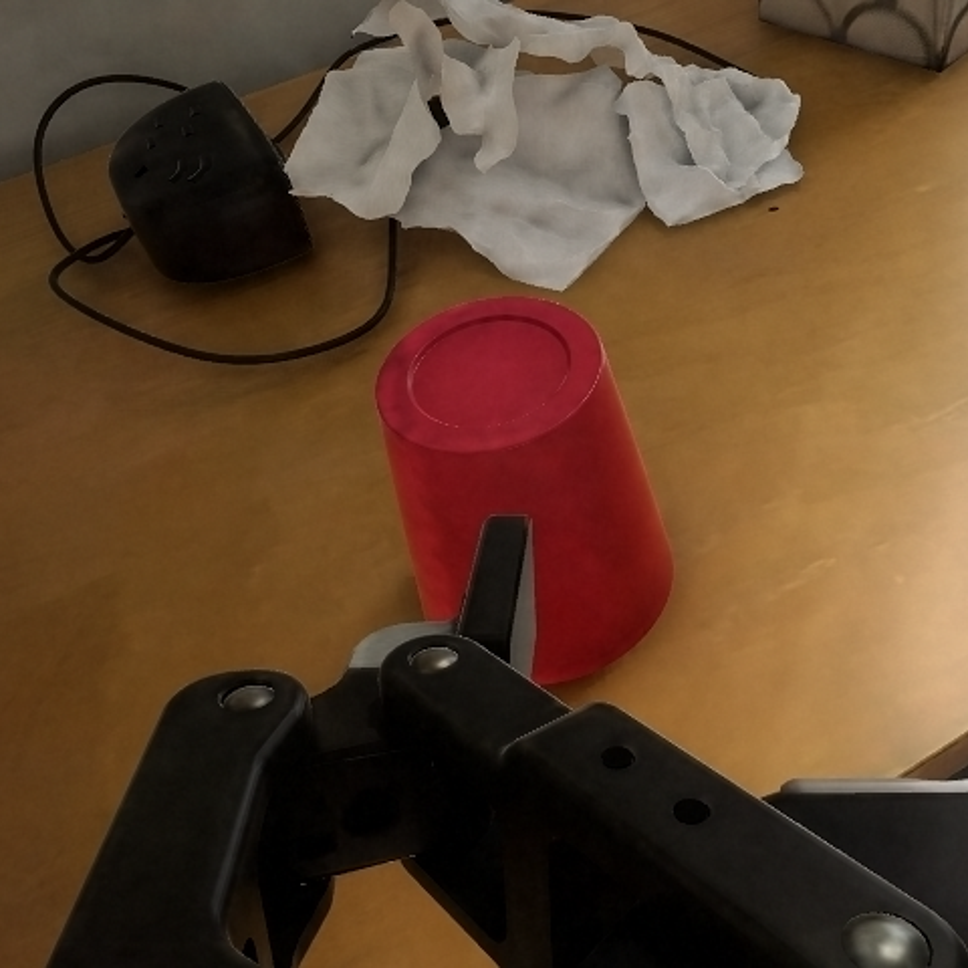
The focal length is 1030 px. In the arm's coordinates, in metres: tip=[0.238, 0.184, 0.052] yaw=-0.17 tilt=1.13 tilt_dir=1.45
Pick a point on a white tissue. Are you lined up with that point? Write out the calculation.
White tissue: pixel (513, 176)
Going straight down, the gripper lands at: (794, 821)
Gap right in the image ~ -0.083 m
Gap up in the image ~ 0.283 m
Image right, in the arm's axes = (cos(yaw), sin(yaw)) = (cos(-0.17), sin(-0.17)) = (0.986, -0.169)
Image up, in the arm's axes = (-sin(yaw), cos(yaw)) = (0.169, 0.986)
Move = gap right * image right + gap up * image up = -0.083 * (0.986, -0.169) + 0.283 * (0.169, 0.986) = (-0.034, 0.293) m
New position = tip + move = (0.238, 0.184) + (-0.034, 0.293) = (0.204, 0.477) m
Length of the move = sqrt((-0.034)**2 + 0.293**2) = 0.295 m
Lined up (within 0.02 m)? 0.295 >= 0.02, so no
